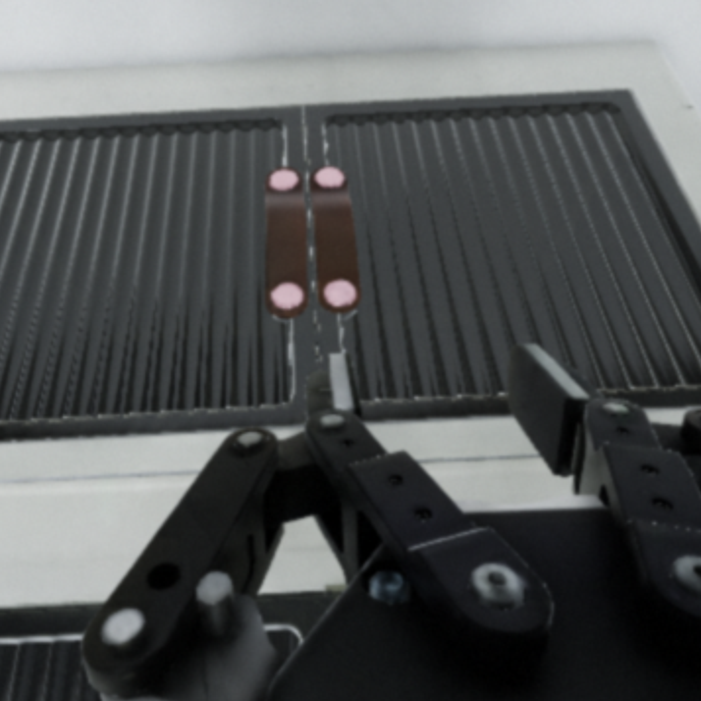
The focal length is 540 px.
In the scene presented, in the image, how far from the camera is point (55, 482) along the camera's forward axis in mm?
204

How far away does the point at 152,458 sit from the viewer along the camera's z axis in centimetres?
21.1

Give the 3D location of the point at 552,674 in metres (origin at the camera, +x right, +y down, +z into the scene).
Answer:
(0.024, 0.039, 0.068)

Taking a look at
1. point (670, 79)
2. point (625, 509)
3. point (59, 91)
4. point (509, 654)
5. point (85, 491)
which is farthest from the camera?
point (670, 79)

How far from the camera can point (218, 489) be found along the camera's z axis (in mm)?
99

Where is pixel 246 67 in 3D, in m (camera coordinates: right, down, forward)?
(-0.067, -0.178, 0.336)

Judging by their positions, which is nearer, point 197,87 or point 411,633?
point 411,633

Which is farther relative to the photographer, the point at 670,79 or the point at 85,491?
the point at 670,79

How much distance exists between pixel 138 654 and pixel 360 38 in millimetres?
358

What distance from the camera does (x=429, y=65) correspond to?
342 millimetres

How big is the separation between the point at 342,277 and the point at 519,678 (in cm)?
20.4

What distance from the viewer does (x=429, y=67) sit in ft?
1.12

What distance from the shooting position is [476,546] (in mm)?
76

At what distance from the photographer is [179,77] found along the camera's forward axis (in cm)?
32.9

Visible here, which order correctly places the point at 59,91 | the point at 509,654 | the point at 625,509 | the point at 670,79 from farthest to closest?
1. the point at 670,79
2. the point at 59,91
3. the point at 625,509
4. the point at 509,654

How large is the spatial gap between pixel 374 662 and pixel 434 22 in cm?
36.1

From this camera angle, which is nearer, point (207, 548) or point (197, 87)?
point (207, 548)

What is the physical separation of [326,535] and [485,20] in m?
0.34

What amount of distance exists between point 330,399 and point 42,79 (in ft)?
1.05

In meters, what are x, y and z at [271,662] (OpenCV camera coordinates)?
(-0.011, 0.043, 0.074)

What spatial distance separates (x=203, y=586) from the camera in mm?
78

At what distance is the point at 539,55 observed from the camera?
13.79 inches

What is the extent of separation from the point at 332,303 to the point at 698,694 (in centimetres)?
19.8
